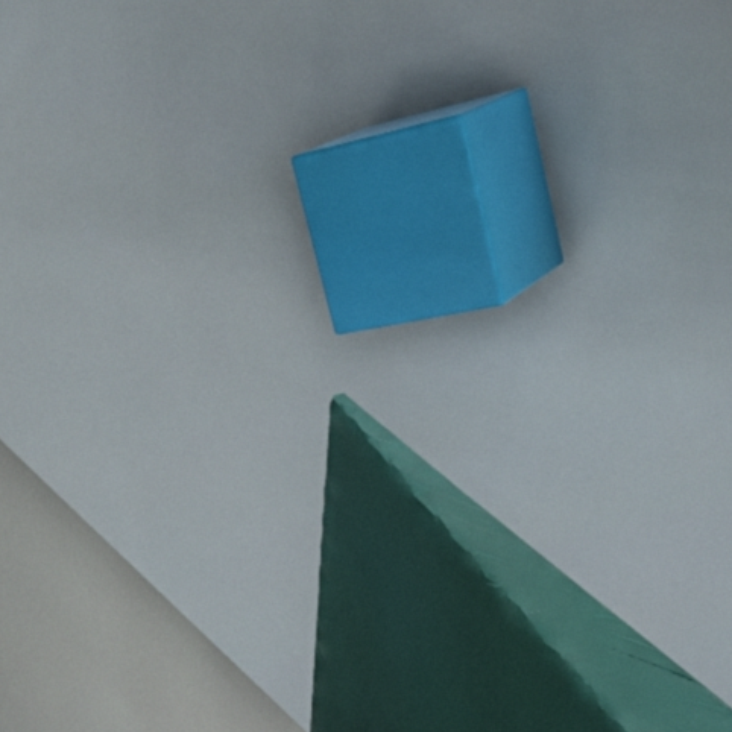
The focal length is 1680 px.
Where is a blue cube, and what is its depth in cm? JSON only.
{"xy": [395, 228], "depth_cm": 17.6}
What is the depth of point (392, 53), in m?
0.190
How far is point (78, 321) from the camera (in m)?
0.226
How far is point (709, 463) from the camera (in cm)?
18.8
